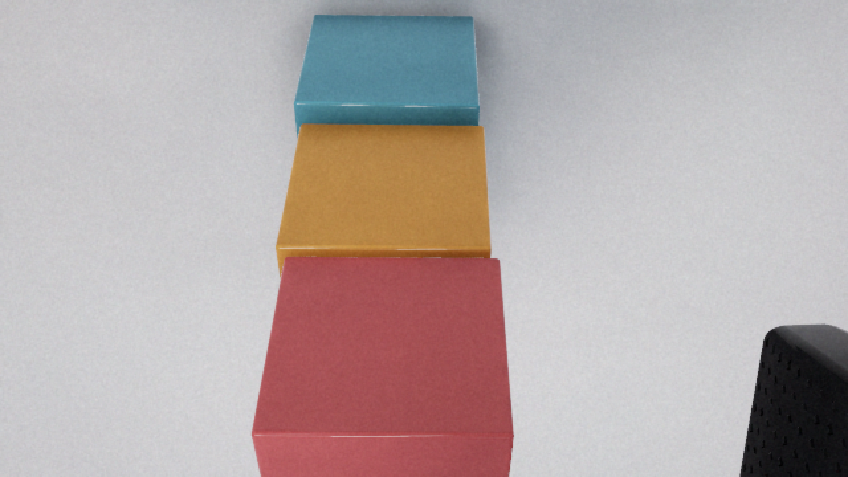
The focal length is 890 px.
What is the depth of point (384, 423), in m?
0.14
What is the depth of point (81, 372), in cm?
31.7
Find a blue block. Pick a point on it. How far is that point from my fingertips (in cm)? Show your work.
Where the fingertips would meet: at (335, 438), depth ≈ 7.9 cm
Blue block: at (341, 54), depth ≈ 20.6 cm
Forward = object depth - fingertip depth = 20.6 - 7.9 = 12.7 cm
Right of the fingertips ≈ -1.1 cm
Down from the fingertips ≈ -6.0 cm
Distance = √(forward² + right² + down²) = √(12.7² + (-1.1)² + (-6.0)²) = 14.1 cm
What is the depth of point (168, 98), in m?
0.24
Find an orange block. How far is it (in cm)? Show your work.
Pixel: (391, 184)
Edge pixels: (284, 201), (487, 190)
Size in the image = √((487 - 284)² + (201 - 190)²) = 203 px
Actual size ≈ 4.0 cm
Distance = focal length × actual size / size in the image = 890 × 4.0 / 203 = 17.5 cm
